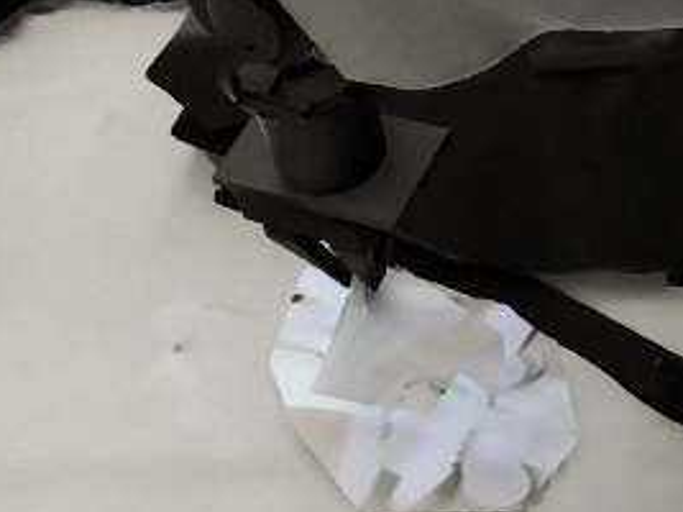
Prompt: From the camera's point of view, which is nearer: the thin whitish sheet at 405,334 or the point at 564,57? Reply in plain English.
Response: I'd say the thin whitish sheet at 405,334.

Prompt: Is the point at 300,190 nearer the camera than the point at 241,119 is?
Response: Yep.

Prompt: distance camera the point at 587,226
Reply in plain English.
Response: 97.1cm or so.

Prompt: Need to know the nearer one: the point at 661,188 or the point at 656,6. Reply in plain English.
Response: The point at 656,6 is nearer.

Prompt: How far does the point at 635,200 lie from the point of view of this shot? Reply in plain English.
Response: It's 97.4cm away.

